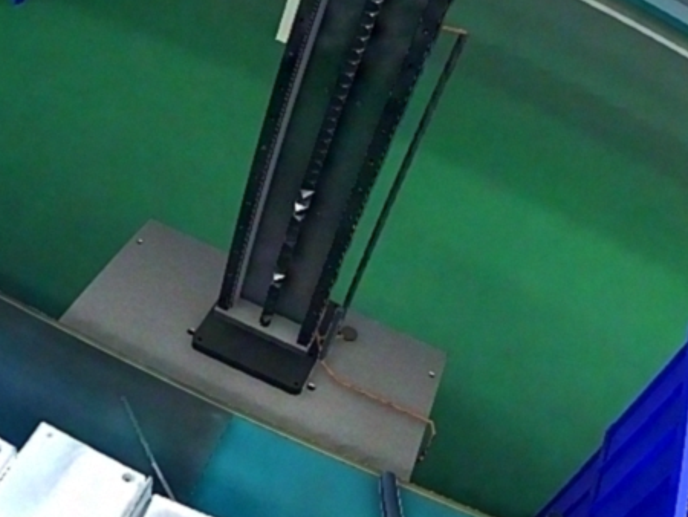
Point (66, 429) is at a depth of 41.3 centimeters.
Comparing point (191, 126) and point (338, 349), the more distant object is point (191, 126).
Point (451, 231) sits 200.4 centimeters from the camera.
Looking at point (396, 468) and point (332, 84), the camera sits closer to point (332, 84).
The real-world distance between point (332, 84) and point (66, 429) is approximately 48.8 centimeters.
